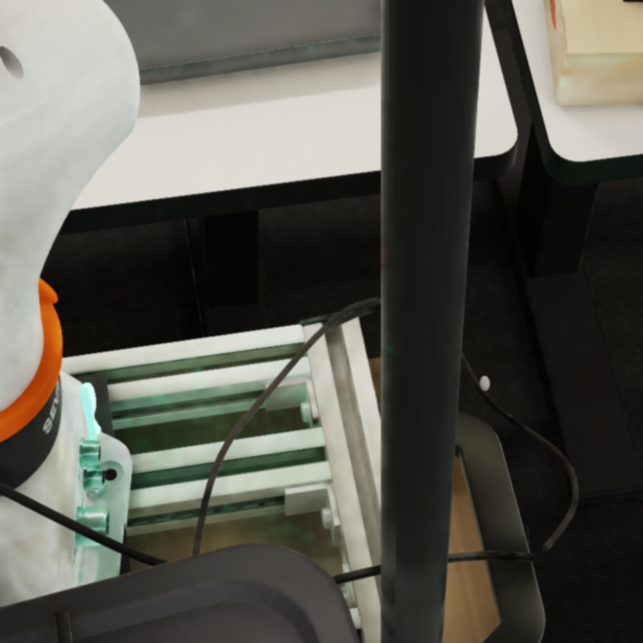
**Which of pixel (464, 455) and pixel (534, 357) is the camera farther from?
Options: pixel (534, 357) | pixel (464, 455)**
pixel (534, 357)

**Pixel (214, 192) — depth?
Options: 0.86 m | 2.21 m | 1.38 m**
1.38 m

**I want to know how far pixel (348, 295) is from the camera.
Options: 0.55 m | 2.22 m | 1.10 m**
2.22 m

**Checking: how far is pixel (32, 602) from pixel (534, 357)?
Options: 1.20 m | 0.84 m**
1.20 m

**So how far away from us is pixel (518, 332) in this picture?
Options: 2.20 m | 4.76 m**
2.20 m

**pixel (32, 602) vs pixel (285, 316), which is further away
Options: pixel (285, 316) | pixel (32, 602)**
pixel (285, 316)

